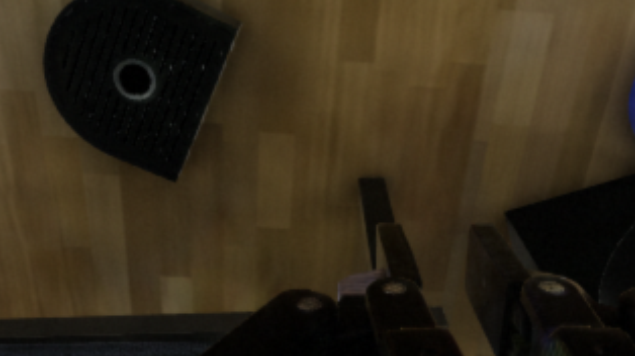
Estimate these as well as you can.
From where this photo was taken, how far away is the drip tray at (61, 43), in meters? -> 0.385 m
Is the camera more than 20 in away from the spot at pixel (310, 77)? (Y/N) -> N
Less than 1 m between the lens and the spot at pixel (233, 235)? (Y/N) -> Y
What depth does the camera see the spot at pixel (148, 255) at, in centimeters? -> 48.6 cm
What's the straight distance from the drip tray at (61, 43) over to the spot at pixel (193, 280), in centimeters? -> 21.5 cm
